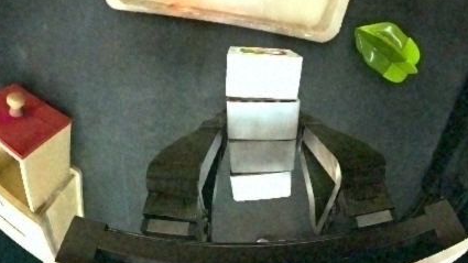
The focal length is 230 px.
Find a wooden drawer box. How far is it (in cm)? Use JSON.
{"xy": [4, 134], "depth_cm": 12.9}
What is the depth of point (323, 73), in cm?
20.8
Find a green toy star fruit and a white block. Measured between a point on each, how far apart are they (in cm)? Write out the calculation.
Green toy star fruit: at (400, 68), depth ≈ 17.8 cm
White block: at (252, 160), depth ≈ 12.4 cm
Difference across the image ≈ 15.6 cm
Depth difference = 17.8 - 12.4 = 5.4 cm
Distance = sqrt(difference across the image^2 + depth difference^2) = sqrt(15.6^2 + 5.4^2) = 16.5 cm
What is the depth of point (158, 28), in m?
0.190
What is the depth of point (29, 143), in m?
0.144
